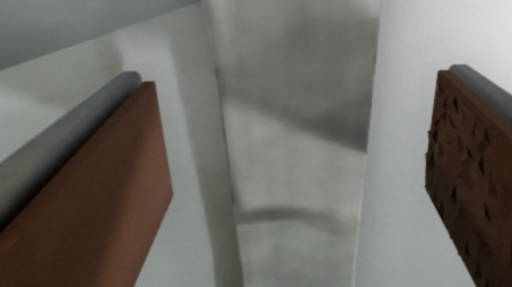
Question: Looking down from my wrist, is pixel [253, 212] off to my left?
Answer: yes

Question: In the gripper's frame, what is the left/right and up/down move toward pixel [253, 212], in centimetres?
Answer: left: 1.0 / down: 2.3

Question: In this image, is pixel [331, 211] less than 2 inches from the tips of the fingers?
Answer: yes

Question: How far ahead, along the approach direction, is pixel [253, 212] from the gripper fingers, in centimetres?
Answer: 0.7

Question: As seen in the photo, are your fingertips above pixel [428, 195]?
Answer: yes

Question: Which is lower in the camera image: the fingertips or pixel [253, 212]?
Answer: pixel [253, 212]

